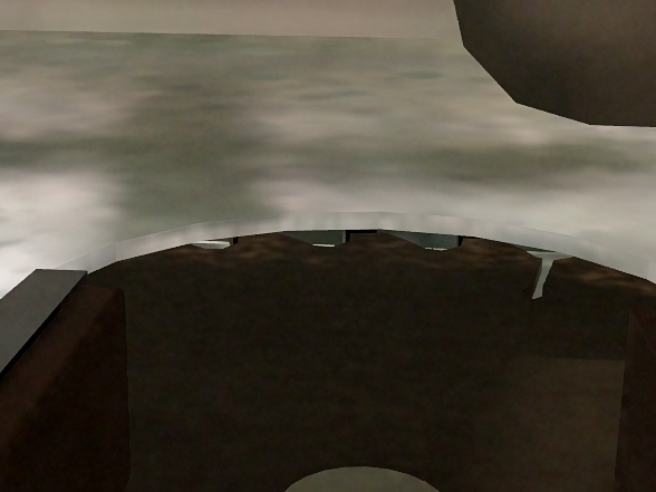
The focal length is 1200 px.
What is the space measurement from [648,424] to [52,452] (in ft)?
0.120

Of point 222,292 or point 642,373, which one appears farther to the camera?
point 222,292

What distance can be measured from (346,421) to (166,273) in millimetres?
56

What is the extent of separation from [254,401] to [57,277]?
0.069 meters

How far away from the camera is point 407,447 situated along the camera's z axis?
139 mm

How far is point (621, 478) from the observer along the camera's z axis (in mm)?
83

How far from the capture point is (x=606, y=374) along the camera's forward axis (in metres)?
0.158

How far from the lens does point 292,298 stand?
18.1 cm

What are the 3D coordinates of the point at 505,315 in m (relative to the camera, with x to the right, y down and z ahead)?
(0.026, 0.010, 0.176)

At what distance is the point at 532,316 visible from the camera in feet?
0.577

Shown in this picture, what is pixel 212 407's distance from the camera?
0.484ft

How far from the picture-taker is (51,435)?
0.067m

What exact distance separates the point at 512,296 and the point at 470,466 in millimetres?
53

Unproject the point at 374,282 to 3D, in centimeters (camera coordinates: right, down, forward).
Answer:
(0.7, 0.6, 18.8)

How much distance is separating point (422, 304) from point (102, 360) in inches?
4.17

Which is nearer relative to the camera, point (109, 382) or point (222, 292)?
point (109, 382)

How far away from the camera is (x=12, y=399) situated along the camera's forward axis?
64mm

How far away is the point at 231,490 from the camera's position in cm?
13.0

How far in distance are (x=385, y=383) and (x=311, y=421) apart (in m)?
0.014

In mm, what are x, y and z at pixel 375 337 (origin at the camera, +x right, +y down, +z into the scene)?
(7, 13, 168)
